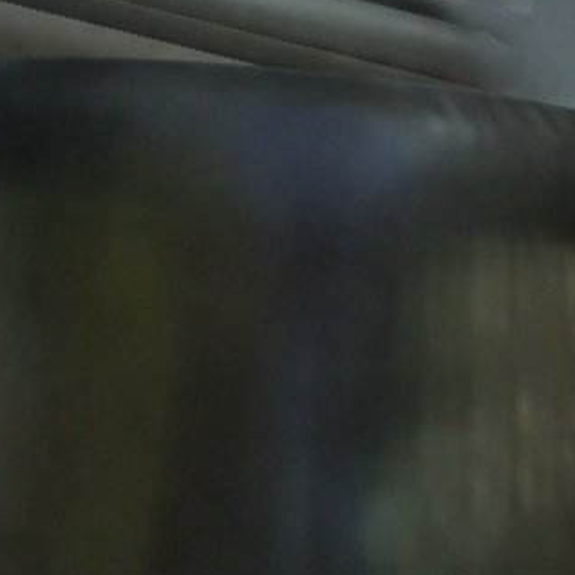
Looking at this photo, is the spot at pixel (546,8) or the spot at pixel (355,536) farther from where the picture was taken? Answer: It's the spot at pixel (546,8).
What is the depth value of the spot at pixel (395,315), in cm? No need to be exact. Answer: Around 6 cm.
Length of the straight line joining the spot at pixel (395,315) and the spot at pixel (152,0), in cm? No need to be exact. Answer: Estimated: 11 cm.
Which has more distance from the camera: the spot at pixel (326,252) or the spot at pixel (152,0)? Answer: The spot at pixel (152,0) is the farther one.
